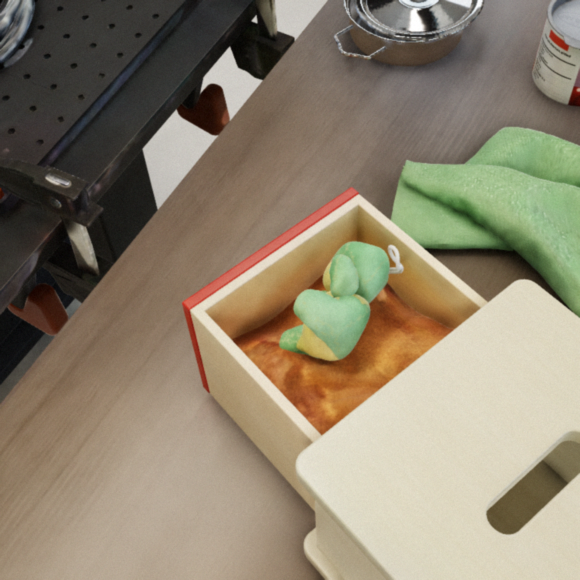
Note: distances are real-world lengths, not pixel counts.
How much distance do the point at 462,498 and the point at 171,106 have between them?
40.7cm

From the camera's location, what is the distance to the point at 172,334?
0.523 m

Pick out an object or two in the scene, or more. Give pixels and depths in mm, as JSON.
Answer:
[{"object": "green yellow plush toy", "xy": [326, 323], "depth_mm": 388}]

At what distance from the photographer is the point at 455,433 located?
14.15 inches

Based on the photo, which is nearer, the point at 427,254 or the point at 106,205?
the point at 427,254

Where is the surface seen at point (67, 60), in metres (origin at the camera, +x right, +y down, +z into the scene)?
(-0.170, -0.175, 0.645)

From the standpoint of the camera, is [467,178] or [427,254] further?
[467,178]

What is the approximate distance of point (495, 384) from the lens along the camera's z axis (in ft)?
1.220

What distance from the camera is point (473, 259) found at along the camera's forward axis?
0.546 meters

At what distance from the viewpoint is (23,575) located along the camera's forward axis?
442mm

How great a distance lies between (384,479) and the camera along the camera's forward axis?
0.349m

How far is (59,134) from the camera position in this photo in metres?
0.602

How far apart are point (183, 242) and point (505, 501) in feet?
0.855

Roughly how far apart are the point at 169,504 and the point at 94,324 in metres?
0.130

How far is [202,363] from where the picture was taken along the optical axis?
18.09 inches

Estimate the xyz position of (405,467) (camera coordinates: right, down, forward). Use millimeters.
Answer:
(48, 74, 352)

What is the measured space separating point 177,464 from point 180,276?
0.425ft

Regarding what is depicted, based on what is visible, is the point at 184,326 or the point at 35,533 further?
the point at 184,326
